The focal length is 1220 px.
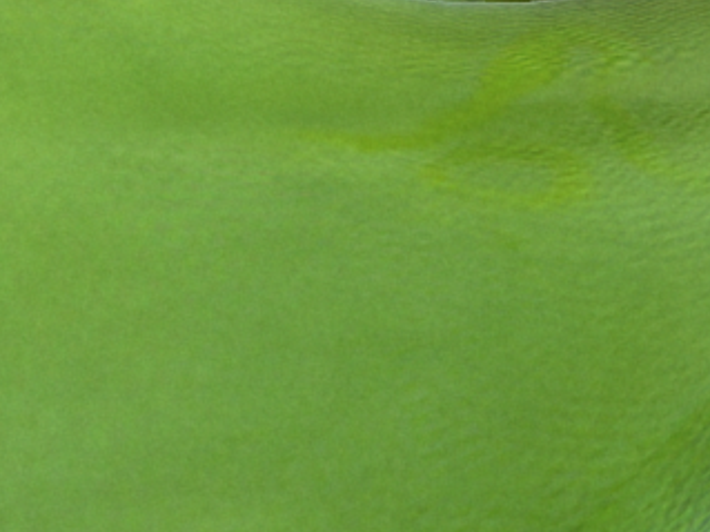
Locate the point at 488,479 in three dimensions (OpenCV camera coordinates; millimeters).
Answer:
(6, 10, 59)

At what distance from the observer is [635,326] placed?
63 mm

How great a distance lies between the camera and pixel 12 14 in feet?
0.199

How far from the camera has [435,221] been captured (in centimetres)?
6.2

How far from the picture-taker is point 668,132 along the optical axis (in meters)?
0.068

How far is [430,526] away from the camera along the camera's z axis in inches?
2.26

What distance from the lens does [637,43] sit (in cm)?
7.3

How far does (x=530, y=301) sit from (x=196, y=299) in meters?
0.017

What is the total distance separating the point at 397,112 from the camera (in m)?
0.066

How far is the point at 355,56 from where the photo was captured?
68 mm

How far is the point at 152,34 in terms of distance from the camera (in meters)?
0.063

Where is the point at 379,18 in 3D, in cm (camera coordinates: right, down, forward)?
(0.1, -1.5, 7.2)

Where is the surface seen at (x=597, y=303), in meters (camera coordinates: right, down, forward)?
(0.012, 0.002, 0.063)
